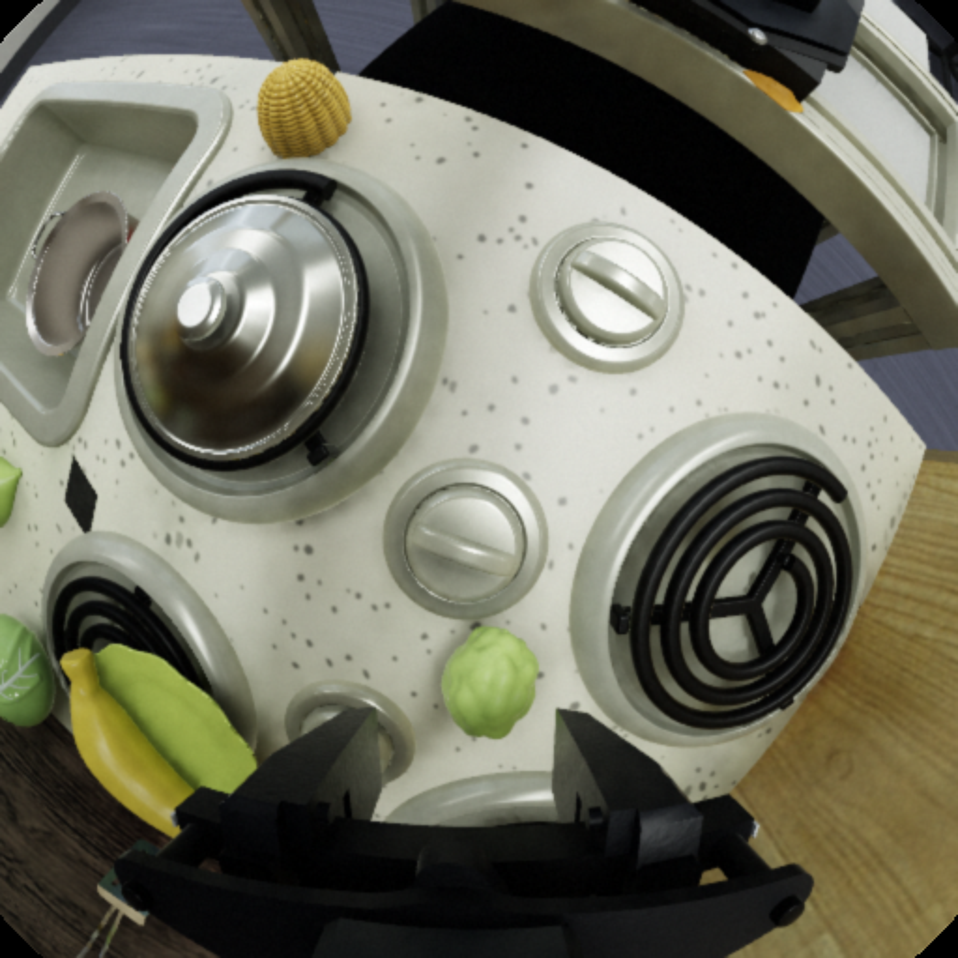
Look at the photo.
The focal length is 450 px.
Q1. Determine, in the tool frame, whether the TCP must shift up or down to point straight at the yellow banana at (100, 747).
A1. It's down.

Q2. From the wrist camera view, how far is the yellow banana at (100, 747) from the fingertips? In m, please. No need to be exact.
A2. approx 0.15 meters

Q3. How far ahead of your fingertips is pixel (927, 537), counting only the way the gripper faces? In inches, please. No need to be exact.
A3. 1 inch or so.

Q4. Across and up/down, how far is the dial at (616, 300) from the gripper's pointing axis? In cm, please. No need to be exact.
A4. You'd move 5 centimeters right and 13 centimeters up.

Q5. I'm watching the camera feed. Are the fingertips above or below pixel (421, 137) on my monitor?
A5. The fingertips appear below pixel (421, 137) in the frame.

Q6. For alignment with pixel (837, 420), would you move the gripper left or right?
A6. I'd say right.

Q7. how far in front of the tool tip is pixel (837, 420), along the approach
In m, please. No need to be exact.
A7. Roughly 0.03 meters.

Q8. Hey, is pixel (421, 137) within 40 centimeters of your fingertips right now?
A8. yep

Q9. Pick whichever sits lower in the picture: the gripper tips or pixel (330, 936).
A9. Pixel (330, 936) is lower in the picture.

